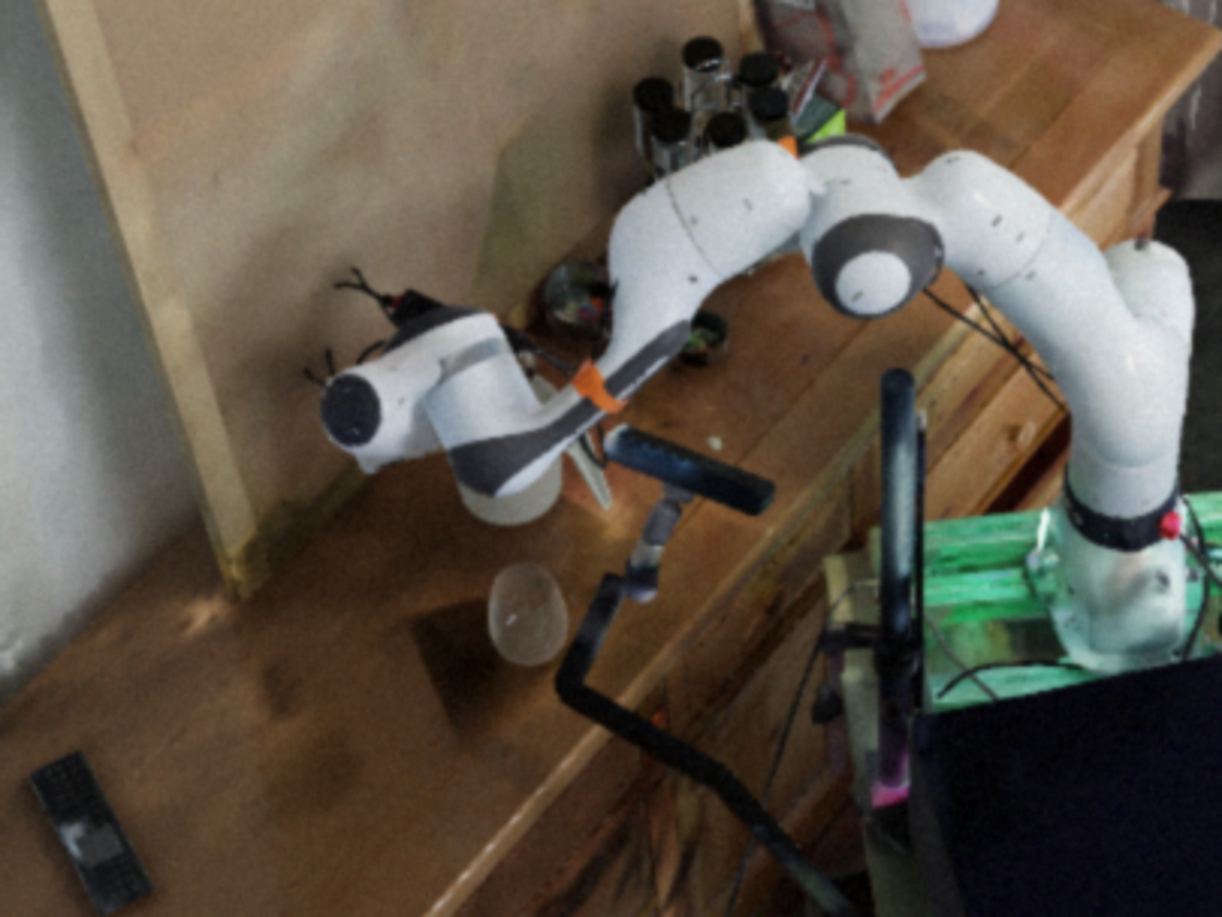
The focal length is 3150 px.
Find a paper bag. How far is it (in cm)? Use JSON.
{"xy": [861, 19], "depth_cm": 357.0}
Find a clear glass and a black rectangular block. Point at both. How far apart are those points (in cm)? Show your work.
Clear glass: pixel (529, 598), depth ~ 319.8 cm
Black rectangular block: pixel (70, 785), depth ~ 304.8 cm
Offset across the image ~ 45.5 cm
Depth offset = 319.8 - 304.8 = 15.0 cm
Straight-line distance = sqrt(offset across the image**2 + depth offset**2) = sqrt(45.5**2 + 15.0**2) = 47.9 cm
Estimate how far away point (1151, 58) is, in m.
3.78
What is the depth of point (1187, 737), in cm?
302.4
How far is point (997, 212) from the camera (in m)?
2.93
